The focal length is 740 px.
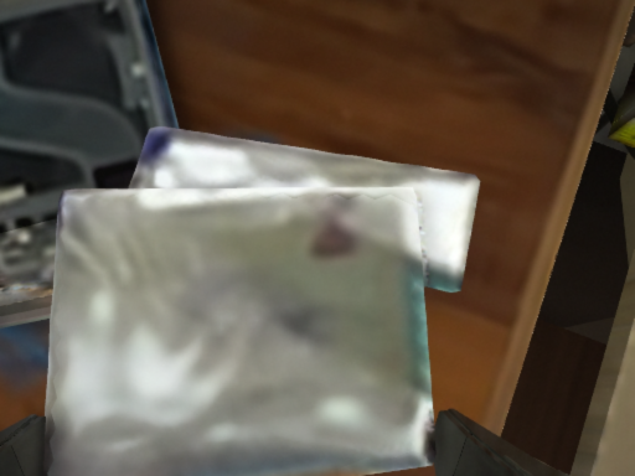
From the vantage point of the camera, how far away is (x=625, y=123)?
0.28 meters

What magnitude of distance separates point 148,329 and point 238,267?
0.84 inches

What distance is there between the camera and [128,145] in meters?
0.22

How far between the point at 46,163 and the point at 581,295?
79.2 centimetres

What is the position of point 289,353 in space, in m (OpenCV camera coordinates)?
(-0.005, 0.023, 0.145)

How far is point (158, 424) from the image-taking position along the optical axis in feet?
0.46

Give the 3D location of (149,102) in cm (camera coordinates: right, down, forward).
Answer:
(-5.0, -4.0, 22.0)

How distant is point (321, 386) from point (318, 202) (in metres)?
0.04

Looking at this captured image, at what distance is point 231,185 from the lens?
0.16 meters

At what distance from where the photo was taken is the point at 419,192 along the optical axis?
0.16m

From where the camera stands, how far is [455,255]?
0.516ft

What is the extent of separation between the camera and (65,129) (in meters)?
0.22

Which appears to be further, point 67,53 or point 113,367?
point 67,53

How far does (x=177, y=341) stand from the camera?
0.471 feet

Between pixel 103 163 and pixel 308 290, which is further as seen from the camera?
pixel 103 163

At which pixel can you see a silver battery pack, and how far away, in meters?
(160, 285), 0.146 meters

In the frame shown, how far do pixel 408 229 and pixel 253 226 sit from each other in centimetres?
3.2

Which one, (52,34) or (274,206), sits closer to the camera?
(274,206)
